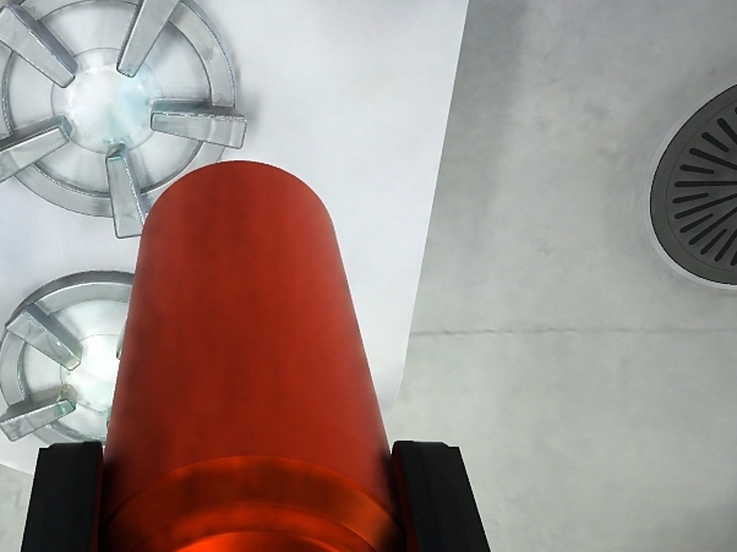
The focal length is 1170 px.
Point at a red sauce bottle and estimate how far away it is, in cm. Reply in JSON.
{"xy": [240, 441], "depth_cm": 12.0}
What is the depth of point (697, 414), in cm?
127.5
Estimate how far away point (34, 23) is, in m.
0.566
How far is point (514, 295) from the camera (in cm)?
119.3
